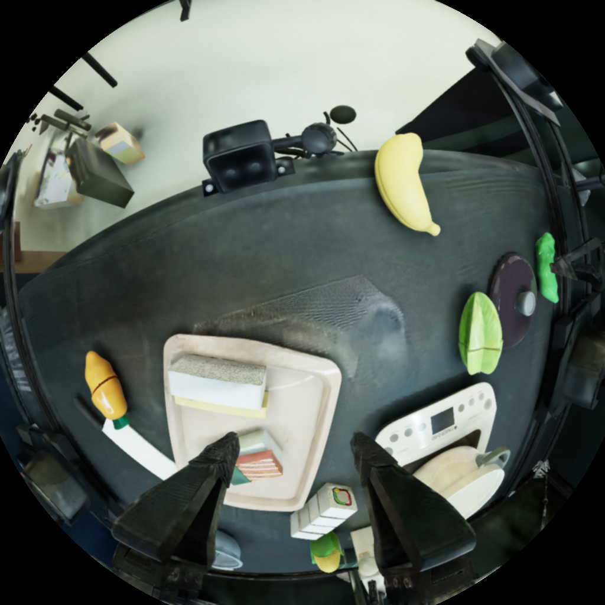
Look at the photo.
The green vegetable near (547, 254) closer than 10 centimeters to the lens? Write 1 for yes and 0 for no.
0

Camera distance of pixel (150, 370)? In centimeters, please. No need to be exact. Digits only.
18

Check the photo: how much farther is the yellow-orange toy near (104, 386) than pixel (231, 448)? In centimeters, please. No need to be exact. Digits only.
5

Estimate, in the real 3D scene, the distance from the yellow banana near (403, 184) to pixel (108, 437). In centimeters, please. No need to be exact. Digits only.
43

